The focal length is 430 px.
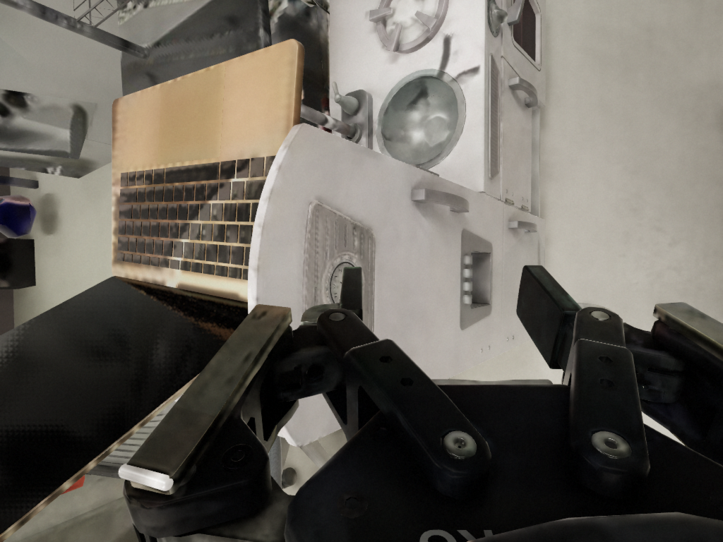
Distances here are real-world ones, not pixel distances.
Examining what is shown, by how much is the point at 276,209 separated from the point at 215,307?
0.393 feet

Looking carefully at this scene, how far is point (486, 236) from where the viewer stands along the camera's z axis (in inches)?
25.76

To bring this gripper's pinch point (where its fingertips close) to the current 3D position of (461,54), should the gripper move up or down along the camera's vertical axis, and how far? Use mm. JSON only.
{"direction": "up", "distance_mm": 341}

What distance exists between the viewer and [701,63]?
85.9 centimetres

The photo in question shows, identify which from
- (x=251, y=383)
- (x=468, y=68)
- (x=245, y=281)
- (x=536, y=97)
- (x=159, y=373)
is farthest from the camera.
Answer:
(x=536, y=97)

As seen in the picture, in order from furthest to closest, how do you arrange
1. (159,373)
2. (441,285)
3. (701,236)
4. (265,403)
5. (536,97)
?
(701,236)
(536,97)
(441,285)
(159,373)
(265,403)

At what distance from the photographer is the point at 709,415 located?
0.364ft

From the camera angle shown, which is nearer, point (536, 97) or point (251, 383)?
point (251, 383)

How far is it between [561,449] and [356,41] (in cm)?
83.9

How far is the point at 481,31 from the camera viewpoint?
2.120 ft

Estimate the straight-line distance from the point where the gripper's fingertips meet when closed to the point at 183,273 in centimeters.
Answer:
32.9

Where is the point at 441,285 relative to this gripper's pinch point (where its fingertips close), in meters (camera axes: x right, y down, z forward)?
(0.068, 0.013, 0.357)

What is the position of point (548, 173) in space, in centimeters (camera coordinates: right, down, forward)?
(44.7, -23.4, 102.6)

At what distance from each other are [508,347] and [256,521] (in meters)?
0.739

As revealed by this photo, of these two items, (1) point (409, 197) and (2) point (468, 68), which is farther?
(2) point (468, 68)

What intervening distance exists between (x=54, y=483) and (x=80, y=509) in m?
1.713

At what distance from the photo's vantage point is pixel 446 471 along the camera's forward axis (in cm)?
7.0

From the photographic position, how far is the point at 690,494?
0.072 meters

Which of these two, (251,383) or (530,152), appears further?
(530,152)

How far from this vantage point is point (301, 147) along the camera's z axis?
329 millimetres

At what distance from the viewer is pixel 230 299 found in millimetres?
381

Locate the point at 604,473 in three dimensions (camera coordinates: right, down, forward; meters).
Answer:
(0.039, 0.033, 0.070)

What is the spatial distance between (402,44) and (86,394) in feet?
2.209

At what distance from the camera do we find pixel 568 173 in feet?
3.281

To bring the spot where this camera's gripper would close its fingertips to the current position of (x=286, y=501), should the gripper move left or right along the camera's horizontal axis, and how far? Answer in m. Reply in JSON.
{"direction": "left", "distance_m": 0.045}

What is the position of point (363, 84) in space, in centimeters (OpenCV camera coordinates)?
(0.3, -33.8, 77.6)

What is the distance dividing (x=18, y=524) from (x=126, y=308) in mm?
234
